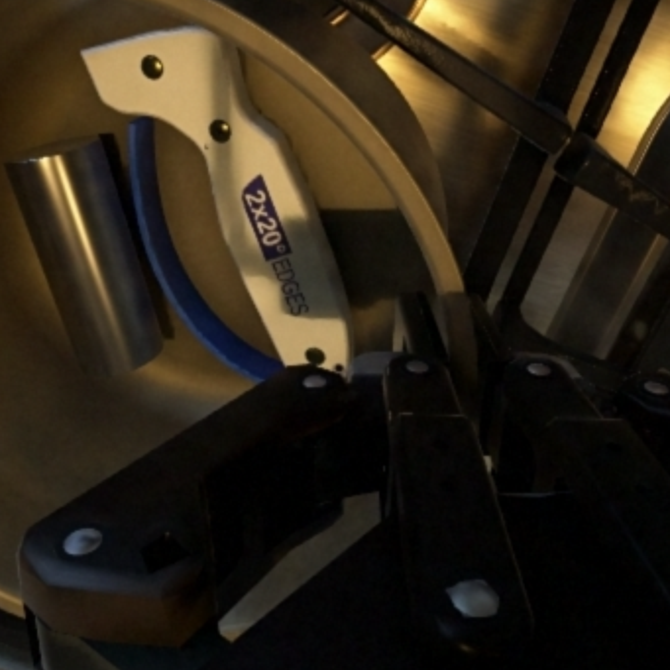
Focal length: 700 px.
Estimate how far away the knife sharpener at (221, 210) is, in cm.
23.7
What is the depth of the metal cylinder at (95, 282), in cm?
23.2
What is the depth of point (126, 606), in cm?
7.7
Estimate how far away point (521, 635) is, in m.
0.067
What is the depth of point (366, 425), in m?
0.119
